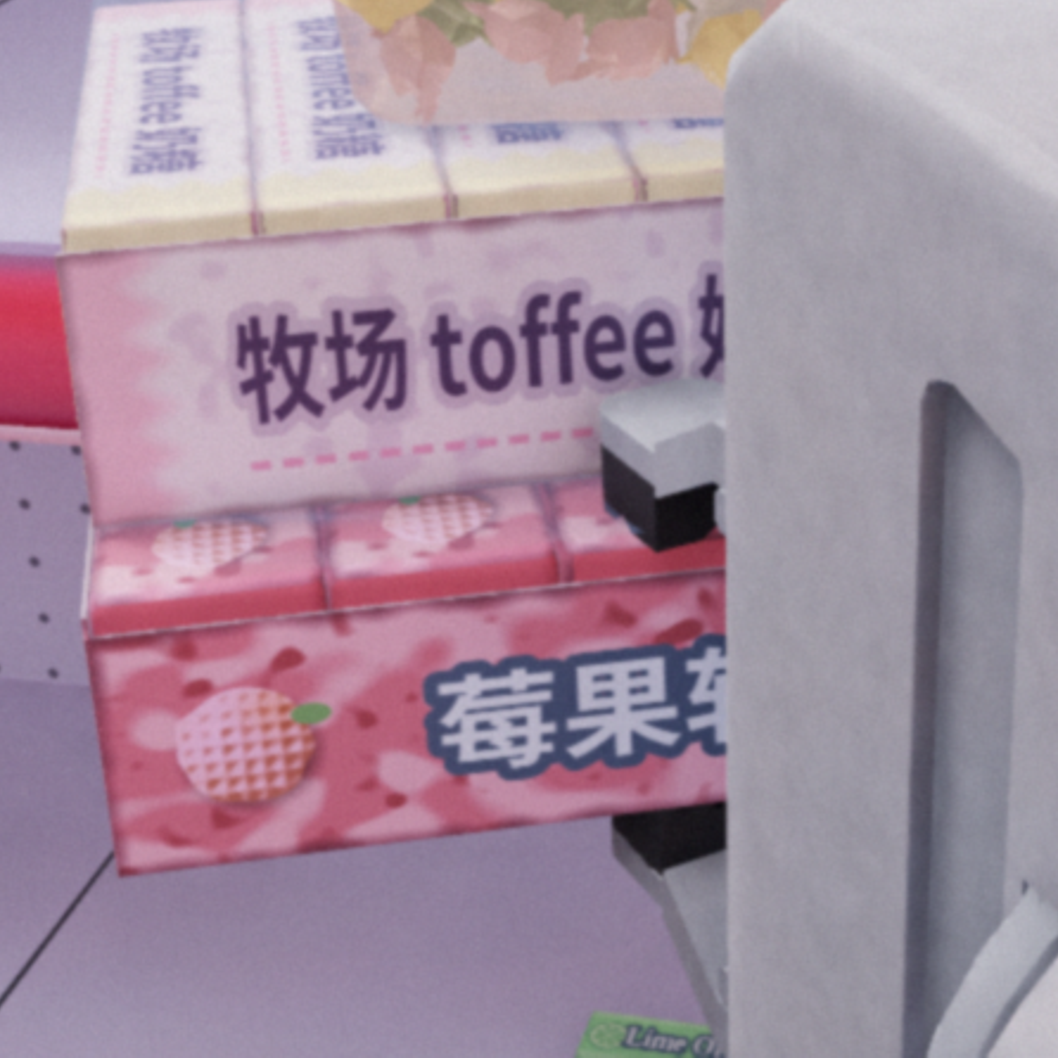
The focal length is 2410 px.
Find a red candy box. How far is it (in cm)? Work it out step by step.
Location: (442, 686)
Edge pixels: (395, 493), (427, 839)
Size in the image = √((427 - 395)² + (839 - 493)²) = 347 px
Real size ≈ 4.5 cm
Depth = focal length × real size / size in the image = 2410 × 4.5 / 347 = 31.3 cm
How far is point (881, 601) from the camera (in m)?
0.24
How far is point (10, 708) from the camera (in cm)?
92.9
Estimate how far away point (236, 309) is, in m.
0.30
